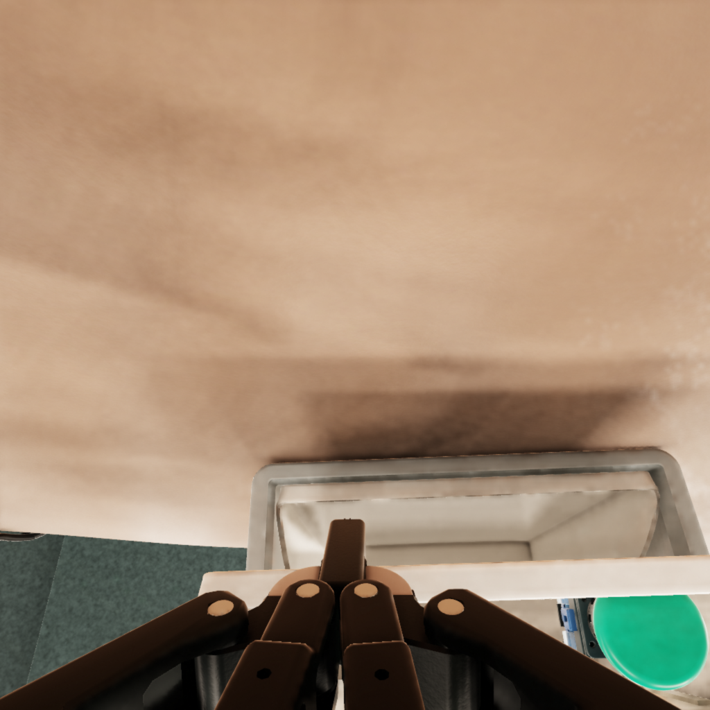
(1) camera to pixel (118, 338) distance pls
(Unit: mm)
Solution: Somewhere near 205 millimetres.
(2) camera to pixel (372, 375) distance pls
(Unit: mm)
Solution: Somewhere near 231 millimetres.
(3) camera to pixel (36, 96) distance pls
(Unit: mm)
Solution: Somewhere near 112 millimetres.
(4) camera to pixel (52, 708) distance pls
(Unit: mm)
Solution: Somewhere near 82 millimetres.
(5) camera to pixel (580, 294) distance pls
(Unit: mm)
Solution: Somewhere near 174 millimetres.
